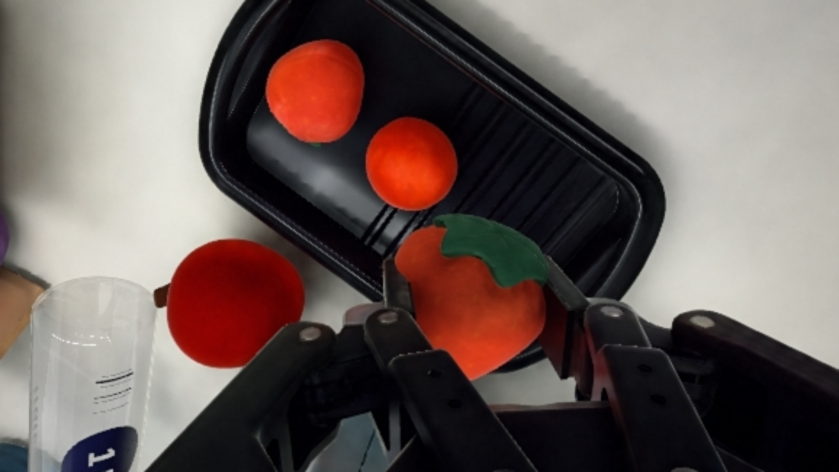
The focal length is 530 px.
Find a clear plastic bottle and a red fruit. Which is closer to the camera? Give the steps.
Clear plastic bottle: pixel (112, 317), depth ≈ 34.4 cm
Red fruit: pixel (212, 321), depth ≈ 28.6 cm
Depths: 28.6 < 34.4
Answer: red fruit
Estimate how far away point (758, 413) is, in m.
0.12
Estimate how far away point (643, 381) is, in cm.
9.3
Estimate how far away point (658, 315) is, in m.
0.31
